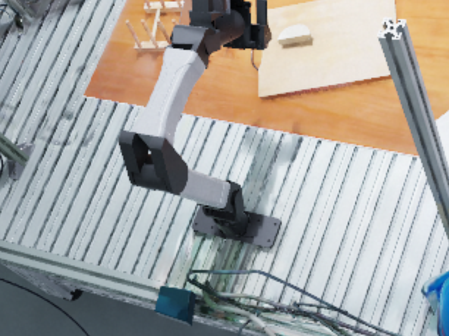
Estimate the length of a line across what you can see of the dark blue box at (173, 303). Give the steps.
Physical span ≈ 8.5 cm
Edges: (157, 299), (194, 309)
Span in pixels = sqrt((194 - 157)^2 + (309 - 299)^2) = 38 px
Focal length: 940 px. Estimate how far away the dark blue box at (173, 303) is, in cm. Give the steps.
Depth = focal length * physical span / span in pixels = 940 * 8.5 / 38 = 210.3 cm
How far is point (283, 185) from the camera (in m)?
2.102
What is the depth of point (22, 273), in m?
2.776
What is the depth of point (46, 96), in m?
2.357
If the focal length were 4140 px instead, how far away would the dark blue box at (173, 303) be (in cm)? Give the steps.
Depth = focal length * physical span / span in pixels = 4140 * 8.5 / 38 = 926.1 cm
